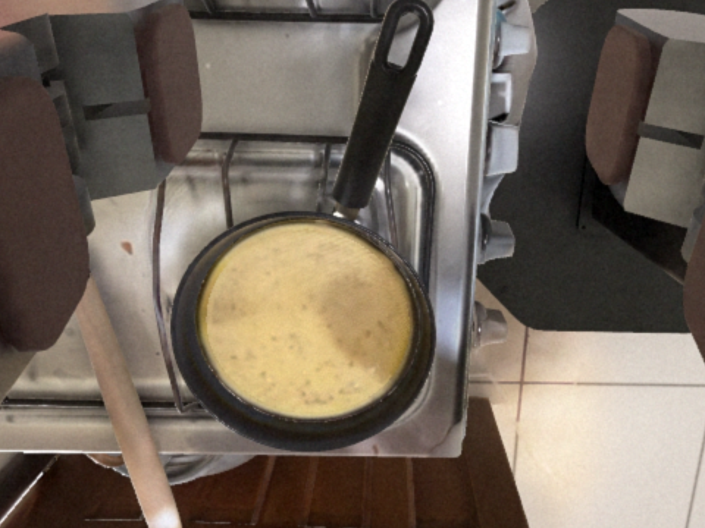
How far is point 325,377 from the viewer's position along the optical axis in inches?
13.26

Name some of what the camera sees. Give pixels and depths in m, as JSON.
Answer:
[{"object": "black wire grate", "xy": [320, 19], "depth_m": 0.315}, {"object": "yellow pancake", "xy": [287, 329], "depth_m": 0.328}, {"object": "wooden spatula", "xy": [119, 385], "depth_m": 0.379}, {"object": "black frying pan", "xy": [364, 141], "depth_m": 0.252}]

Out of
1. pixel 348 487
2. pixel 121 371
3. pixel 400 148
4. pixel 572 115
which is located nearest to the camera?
pixel 400 148

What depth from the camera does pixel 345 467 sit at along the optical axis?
1065 mm

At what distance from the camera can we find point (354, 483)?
3.368 feet

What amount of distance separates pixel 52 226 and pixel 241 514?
975mm

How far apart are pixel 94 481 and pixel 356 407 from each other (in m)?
0.817

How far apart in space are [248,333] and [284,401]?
0.046m

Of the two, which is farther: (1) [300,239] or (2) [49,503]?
(2) [49,503]

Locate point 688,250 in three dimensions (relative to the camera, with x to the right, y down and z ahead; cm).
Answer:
(5.8, -0.2, 9.9)

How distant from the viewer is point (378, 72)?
0.232m

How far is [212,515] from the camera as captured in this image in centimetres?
94.8

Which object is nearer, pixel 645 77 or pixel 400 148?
pixel 645 77

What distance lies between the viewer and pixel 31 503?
37.13 inches

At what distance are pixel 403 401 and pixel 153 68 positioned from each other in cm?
25.0

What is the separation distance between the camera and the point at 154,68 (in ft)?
0.362

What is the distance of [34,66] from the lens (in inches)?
2.96

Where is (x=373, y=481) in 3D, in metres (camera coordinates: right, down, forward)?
(0.037, 0.370, 1.010)
